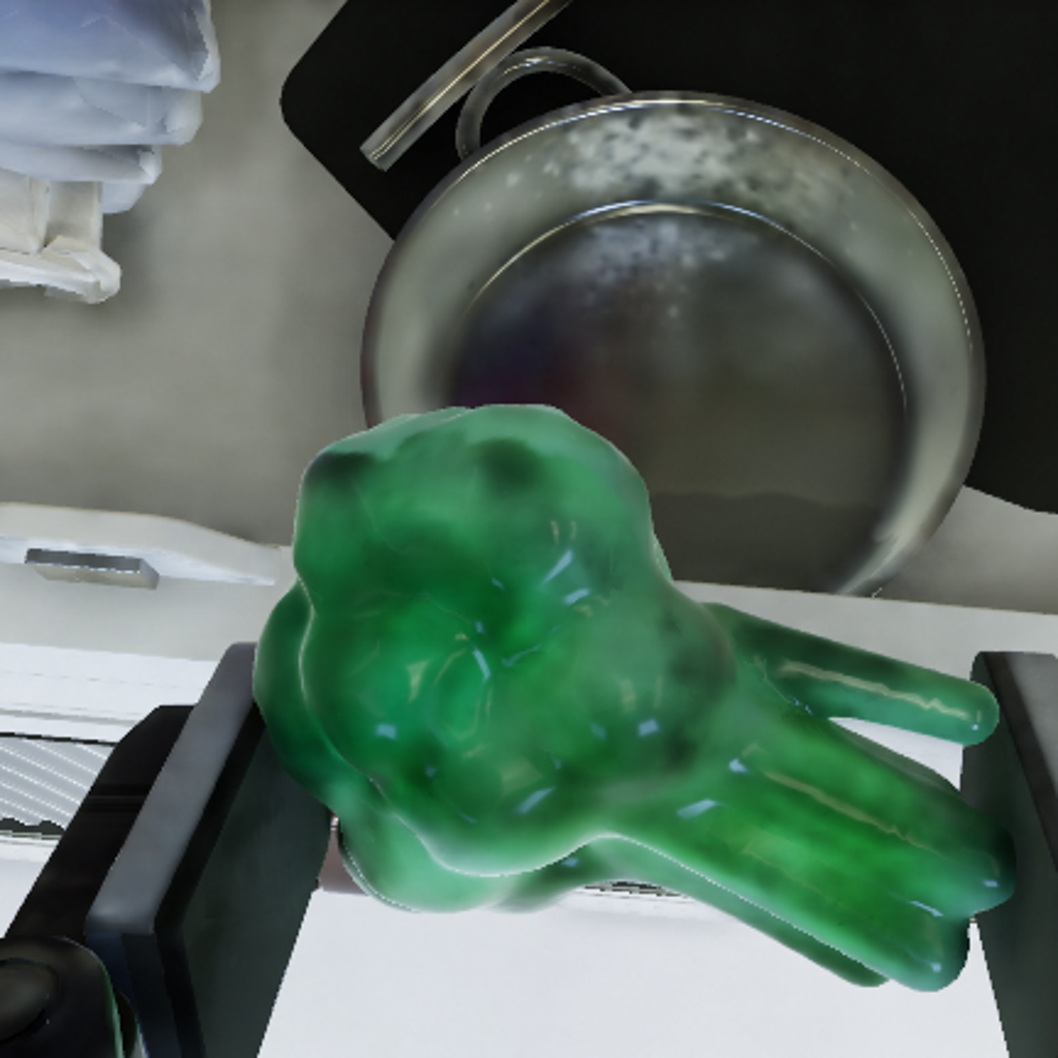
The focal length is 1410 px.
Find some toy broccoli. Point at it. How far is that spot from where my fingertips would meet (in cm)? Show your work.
Where the fingertips would meet: at (638, 715), depth ≈ 13.1 cm
Toy broccoli: at (718, 770), depth ≈ 10.3 cm
Forward = object depth - fingertip depth = 10.3 - 13.1 = -2.8 cm
Right of the fingertips ≈ 0.6 cm
Down from the fingertips ≈ 0.0 cm
Distance = √(forward² + right² + down²) = √((-2.8)² + 0.6² + 0.0²) = 2.9 cm
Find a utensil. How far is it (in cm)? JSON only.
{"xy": [434, 101], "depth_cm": 22.9}
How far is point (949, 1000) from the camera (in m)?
0.473
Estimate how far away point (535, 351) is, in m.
0.239
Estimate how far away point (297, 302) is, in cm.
24.4
